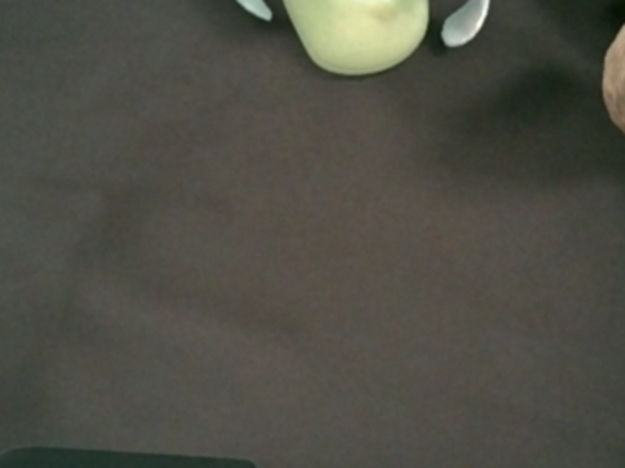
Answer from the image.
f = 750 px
Q: camera to the point at (290, 373) distance pls
Give it in cm. A rough figure will do.
A: 27 centimeters
Q: Which object lies further away from the lens, the point at (597, 332) or the point at (4, 82)?
A: The point at (4, 82)
Q: Does the gap between the lens and the point at (120, 405) exceed 10 centimeters?
A: Yes
Q: Distance between the point at (605, 19) and the point at (299, 207) please
Give it in cm. A rough figure will do.
A: 20 centimeters
Q: which is deeper the point at (299, 207) or the point at (605, 19)
A: The point at (605, 19)
Q: Depth of the point at (469, 225) from the viewer? Give it in cm. A rough figure will do.
A: 31 centimeters
Q: Next, the distance between the point at (597, 332) and the point at (469, 225). Give it in cm. A rough figure will do.
A: 7 centimeters
